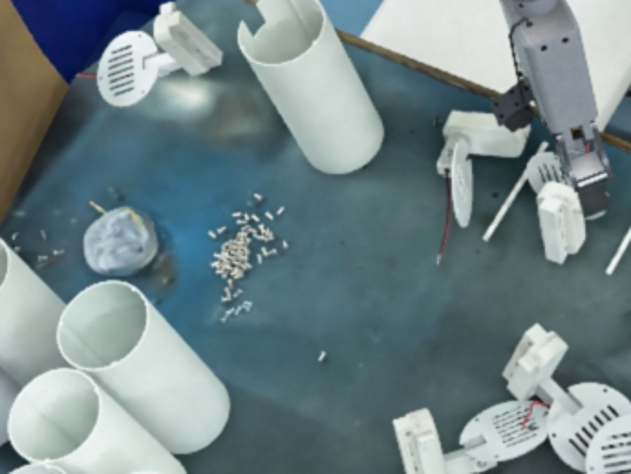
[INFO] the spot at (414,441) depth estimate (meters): 1.40
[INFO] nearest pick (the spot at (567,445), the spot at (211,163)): spot at (567,445)
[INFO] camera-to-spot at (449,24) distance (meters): 1.98
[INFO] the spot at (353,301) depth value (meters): 1.56
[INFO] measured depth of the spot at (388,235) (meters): 1.59
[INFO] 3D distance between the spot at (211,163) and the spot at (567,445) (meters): 0.51
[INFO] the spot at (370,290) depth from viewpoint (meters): 1.56
